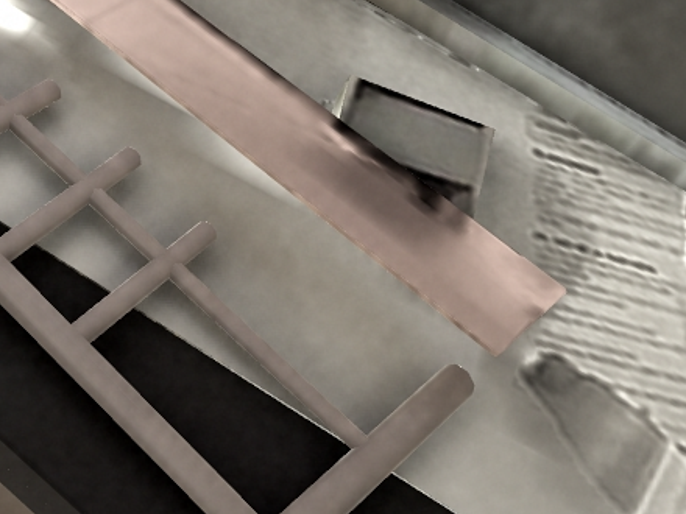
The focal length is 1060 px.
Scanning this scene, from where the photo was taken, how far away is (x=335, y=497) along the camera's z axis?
221 mm

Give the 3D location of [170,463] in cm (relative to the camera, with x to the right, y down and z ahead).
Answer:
(-3.4, 4.1, 21.4)

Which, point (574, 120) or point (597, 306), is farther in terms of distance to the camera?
point (574, 120)

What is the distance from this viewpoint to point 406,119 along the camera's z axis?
27.5 cm

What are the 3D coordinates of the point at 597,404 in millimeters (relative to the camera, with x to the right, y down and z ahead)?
(65, 37, 269)

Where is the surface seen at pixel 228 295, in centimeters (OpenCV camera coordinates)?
(-2.6, 0.9, 24.5)

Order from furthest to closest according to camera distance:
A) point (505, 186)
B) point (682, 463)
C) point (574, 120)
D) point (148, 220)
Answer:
point (574, 120)
point (505, 186)
point (682, 463)
point (148, 220)

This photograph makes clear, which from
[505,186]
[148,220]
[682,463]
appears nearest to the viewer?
[148,220]

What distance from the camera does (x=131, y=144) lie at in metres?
0.254

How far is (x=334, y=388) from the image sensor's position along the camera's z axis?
0.800 feet

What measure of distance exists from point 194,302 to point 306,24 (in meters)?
0.094

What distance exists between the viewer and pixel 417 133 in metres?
0.274

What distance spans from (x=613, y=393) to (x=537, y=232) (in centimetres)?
4.8

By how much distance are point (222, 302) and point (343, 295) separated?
0.034 m

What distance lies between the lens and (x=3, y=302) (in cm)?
21.8

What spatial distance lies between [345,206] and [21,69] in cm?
8.9

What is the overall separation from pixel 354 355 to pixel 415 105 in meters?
0.071

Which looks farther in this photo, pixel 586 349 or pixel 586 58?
pixel 586 58

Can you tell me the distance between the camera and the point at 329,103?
283 millimetres

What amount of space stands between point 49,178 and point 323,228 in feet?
0.217

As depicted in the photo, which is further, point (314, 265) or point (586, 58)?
point (586, 58)

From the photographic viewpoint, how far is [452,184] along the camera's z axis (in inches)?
10.64

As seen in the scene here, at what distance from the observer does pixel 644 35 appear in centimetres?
29.0
